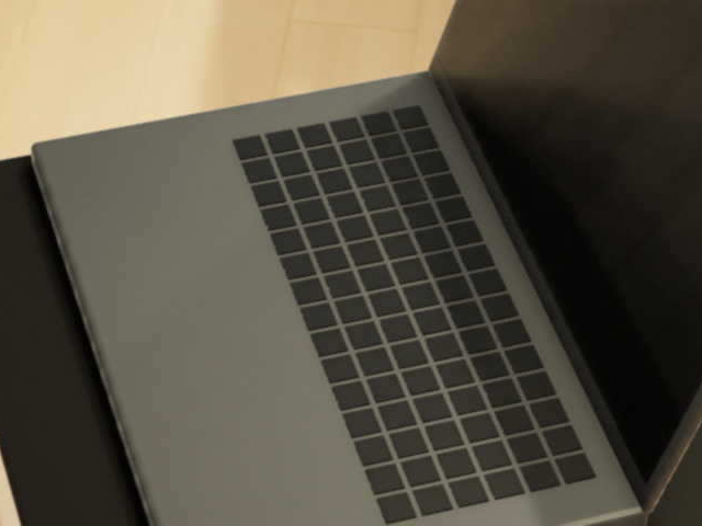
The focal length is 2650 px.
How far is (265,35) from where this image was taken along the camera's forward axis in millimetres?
2850

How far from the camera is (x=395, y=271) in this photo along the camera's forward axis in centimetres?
142.4

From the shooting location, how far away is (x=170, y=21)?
286.3cm

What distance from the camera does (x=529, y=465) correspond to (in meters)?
1.336

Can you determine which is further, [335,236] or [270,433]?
[335,236]

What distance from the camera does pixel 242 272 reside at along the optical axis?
142.1 centimetres

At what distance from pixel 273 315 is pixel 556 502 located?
18.8cm

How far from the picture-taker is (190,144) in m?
1.487

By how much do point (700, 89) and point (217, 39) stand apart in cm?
161.5

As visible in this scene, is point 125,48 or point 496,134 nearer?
point 496,134

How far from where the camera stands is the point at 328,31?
2.858 metres

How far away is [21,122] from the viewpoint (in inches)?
108.29

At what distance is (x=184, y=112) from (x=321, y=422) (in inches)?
56.86

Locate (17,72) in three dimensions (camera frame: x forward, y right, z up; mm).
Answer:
(2801, -354, 202)

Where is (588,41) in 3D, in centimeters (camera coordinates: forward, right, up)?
(136.5, 12.2, 11.4)

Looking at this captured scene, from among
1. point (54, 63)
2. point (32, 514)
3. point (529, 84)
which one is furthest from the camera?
point (54, 63)

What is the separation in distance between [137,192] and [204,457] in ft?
0.630

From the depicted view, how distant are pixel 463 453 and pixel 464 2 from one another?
0.288 meters

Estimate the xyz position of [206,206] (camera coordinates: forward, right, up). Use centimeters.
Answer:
(145.4, -7.9, 3.1)

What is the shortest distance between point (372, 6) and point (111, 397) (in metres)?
1.572

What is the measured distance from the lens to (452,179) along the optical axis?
147.5cm

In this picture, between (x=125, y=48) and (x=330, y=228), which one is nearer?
(x=330, y=228)

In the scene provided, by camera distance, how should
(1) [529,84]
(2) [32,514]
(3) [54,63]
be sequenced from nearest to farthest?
(2) [32,514]
(1) [529,84]
(3) [54,63]
